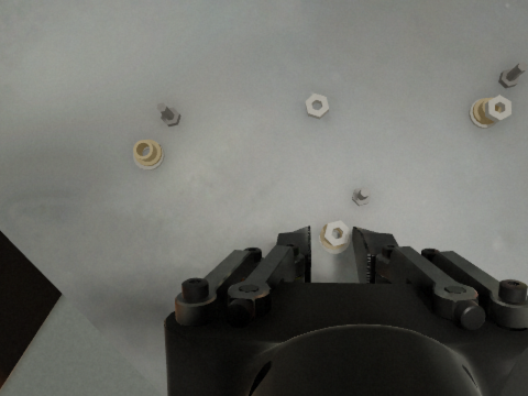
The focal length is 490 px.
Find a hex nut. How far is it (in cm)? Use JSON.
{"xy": [322, 100], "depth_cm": 25.7}
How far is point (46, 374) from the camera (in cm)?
71.7
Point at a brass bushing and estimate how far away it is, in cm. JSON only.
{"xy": [138, 151], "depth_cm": 25.0}
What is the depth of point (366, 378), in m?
0.076
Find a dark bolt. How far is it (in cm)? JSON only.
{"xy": [513, 74], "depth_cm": 25.1}
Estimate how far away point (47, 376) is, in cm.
71.7
